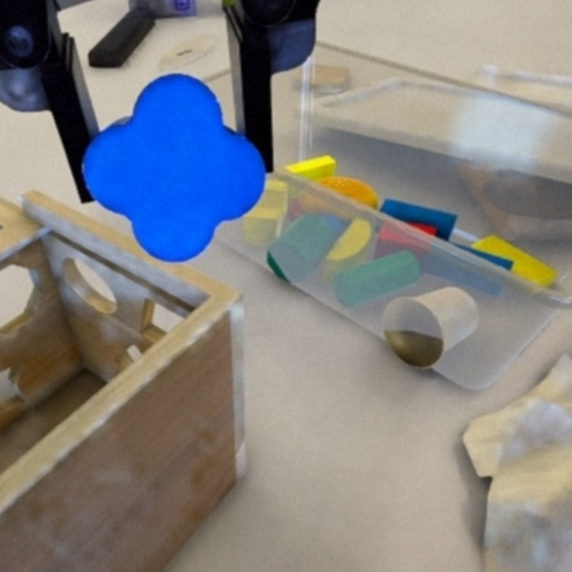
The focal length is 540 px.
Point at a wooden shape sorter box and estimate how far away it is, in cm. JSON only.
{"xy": [71, 484], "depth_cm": 17.9}
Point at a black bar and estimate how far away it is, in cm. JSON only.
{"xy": [104, 58], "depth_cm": 76.6}
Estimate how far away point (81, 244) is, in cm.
26.3
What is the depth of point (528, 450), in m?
0.295
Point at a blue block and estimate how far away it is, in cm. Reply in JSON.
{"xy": [160, 179], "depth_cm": 12.8}
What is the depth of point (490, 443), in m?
0.305
